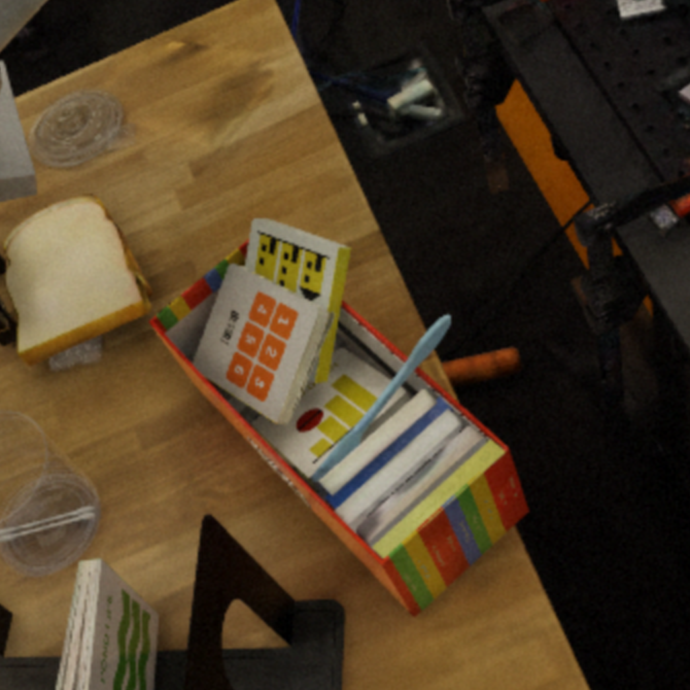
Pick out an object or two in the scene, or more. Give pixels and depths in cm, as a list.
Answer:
- book (359, 456): 74.1 cm
- clear cup (48, 499): 81.0 cm

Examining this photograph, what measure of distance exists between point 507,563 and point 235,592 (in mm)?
187

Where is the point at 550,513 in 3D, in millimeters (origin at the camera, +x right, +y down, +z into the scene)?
(271, 223, 1557)

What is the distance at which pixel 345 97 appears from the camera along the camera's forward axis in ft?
6.74

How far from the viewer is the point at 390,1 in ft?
7.09

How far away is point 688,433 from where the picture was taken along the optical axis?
1341mm

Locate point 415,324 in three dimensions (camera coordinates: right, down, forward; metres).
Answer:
(0.053, -0.016, 0.900)

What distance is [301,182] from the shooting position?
1.01 metres

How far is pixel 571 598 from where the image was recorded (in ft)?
4.89

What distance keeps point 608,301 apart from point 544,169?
1.01 meters

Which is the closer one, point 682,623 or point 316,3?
point 682,623

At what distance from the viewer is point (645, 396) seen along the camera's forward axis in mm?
1538

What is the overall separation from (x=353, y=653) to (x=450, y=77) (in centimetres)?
142.0

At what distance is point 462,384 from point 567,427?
6.32 inches

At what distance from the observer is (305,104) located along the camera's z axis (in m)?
1.05

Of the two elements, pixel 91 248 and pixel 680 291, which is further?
pixel 91 248

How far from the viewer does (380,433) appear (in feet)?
2.44

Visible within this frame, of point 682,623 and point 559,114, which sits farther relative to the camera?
point 682,623
